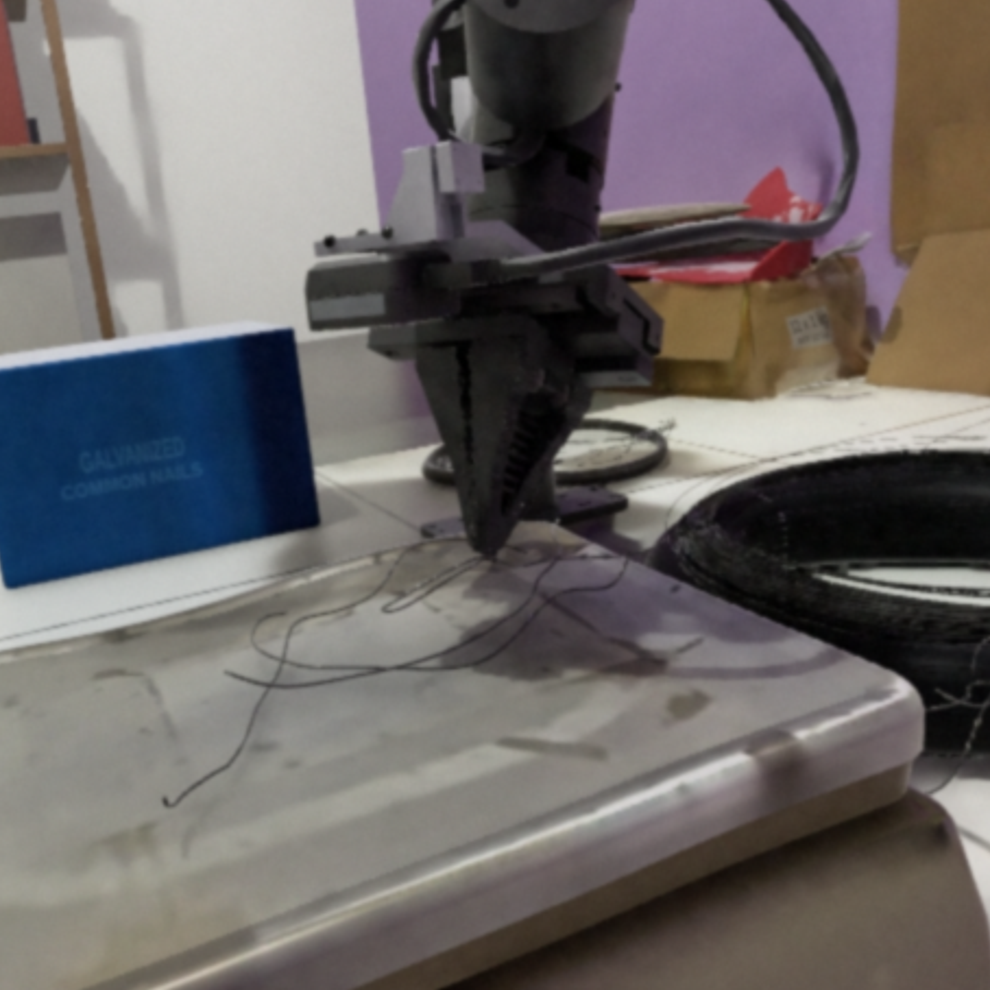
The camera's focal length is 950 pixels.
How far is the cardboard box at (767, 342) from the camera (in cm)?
138.4
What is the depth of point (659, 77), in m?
1.873
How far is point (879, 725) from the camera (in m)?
0.268
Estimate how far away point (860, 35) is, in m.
1.443
